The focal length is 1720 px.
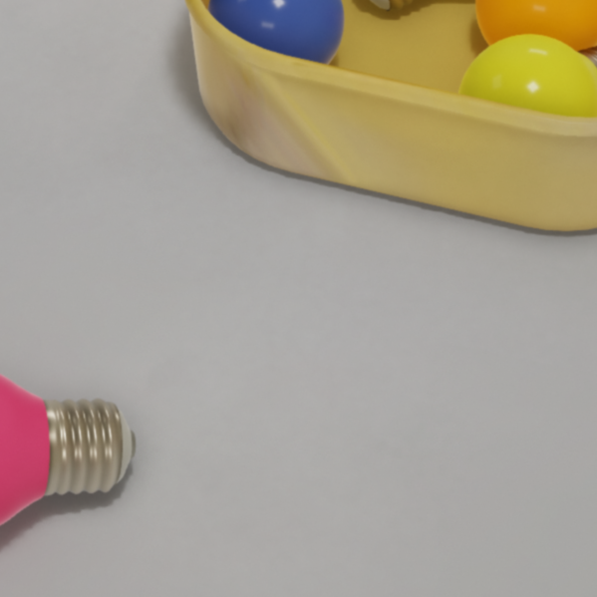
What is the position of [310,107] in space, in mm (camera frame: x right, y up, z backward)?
(3, 56, -503)

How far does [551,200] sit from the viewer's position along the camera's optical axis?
50.5cm

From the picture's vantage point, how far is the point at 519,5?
1.737 feet

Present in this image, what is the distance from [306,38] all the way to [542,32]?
0.242ft

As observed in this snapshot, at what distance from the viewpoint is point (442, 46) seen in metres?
0.568

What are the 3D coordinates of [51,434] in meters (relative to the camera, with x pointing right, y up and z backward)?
(-0.063, -0.034, -0.442)

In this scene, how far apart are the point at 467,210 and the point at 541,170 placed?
34 millimetres

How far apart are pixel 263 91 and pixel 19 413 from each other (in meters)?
0.128

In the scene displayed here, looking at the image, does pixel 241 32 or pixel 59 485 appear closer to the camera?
pixel 59 485

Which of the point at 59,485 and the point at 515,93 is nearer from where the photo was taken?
the point at 59,485

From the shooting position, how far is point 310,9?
525mm

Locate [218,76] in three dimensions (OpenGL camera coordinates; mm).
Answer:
(-24, 67, -516)

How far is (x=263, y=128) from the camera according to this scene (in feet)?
1.703

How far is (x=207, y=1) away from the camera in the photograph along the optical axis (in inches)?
21.44

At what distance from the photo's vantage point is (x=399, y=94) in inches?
19.11

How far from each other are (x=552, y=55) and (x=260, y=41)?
3.52 inches

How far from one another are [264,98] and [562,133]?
3.54 inches

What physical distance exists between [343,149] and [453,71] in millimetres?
66

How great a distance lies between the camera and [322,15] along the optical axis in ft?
1.730

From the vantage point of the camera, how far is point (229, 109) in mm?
524
